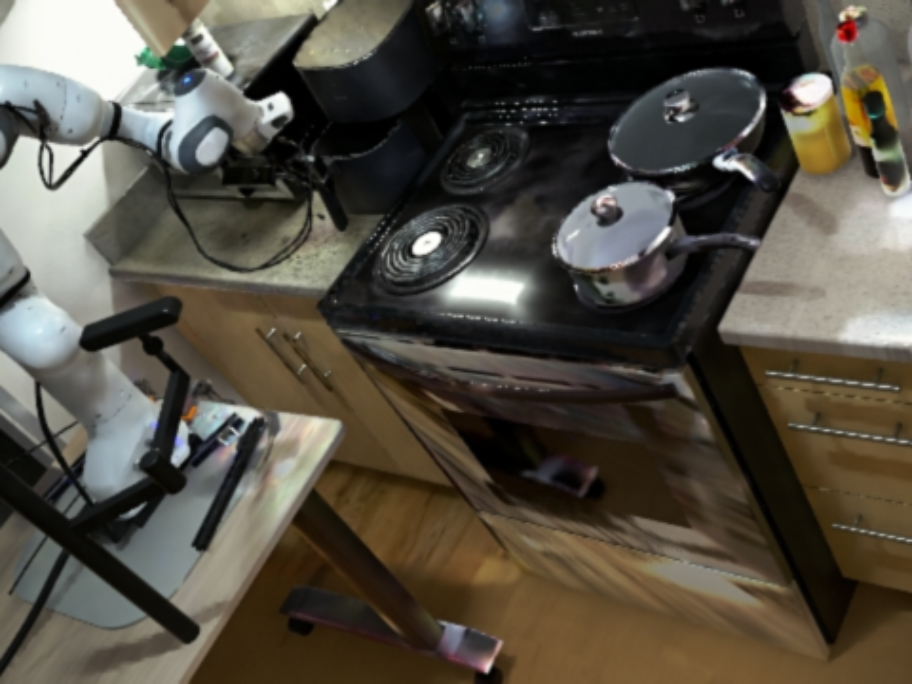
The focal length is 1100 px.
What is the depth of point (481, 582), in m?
2.64
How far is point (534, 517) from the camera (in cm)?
228.0
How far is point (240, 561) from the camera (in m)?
1.79
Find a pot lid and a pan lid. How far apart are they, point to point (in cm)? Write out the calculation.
Pot lid: at (595, 230), depth ≈ 163.0 cm
Pan lid: at (707, 130), depth ≈ 172.6 cm
Offset in the image plane ≈ 24.7 cm
Depth offset = 172.6 − 163.0 = 9.6 cm
Distance = √(offset in the image plane² + depth offset²) = √(24.7² + 9.6²) = 26.5 cm
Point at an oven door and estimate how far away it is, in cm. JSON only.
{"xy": [618, 430], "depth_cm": 181.0}
